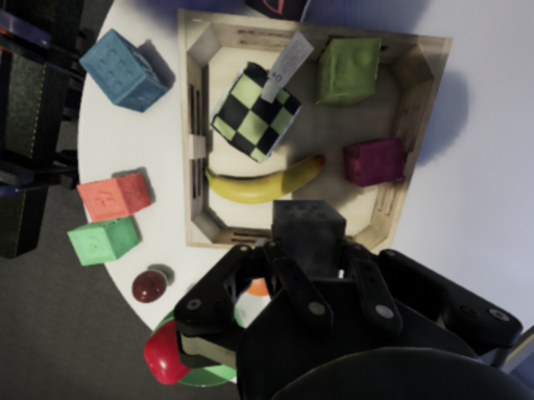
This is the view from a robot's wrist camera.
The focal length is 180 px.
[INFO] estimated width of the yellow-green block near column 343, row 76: 2.9 inches.
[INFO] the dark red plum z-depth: 11.7 inches.
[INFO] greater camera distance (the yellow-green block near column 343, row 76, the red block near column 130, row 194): The red block.
